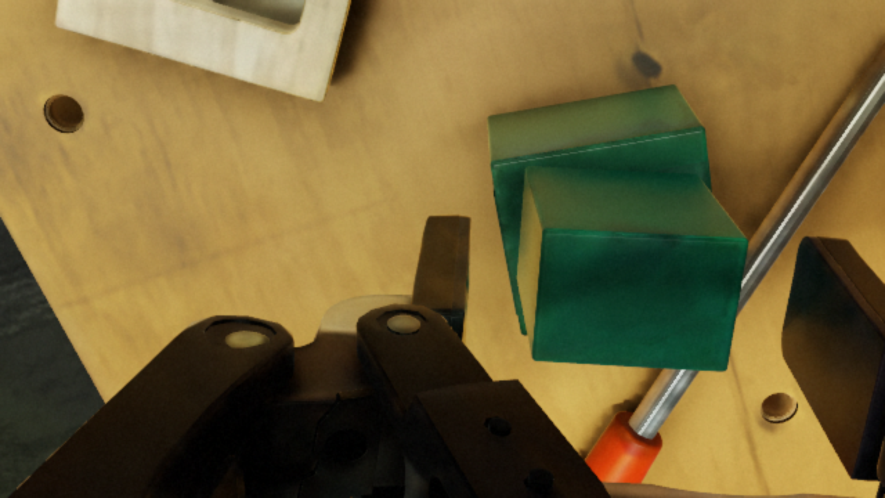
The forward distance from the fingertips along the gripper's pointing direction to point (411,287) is 4.9 centimeters.
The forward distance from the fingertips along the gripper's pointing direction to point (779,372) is 4.9 centimeters.
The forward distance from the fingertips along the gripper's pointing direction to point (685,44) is 4.9 centimeters.
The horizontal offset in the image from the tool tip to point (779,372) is 4.5 centimeters right.
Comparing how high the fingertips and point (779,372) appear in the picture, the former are higher.
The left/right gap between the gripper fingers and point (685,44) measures 1.6 centimeters right.
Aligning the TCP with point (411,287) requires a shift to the left.
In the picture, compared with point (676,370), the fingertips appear higher.
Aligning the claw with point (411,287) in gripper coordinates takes 3.9 centimeters left and 2.7 centimeters down.
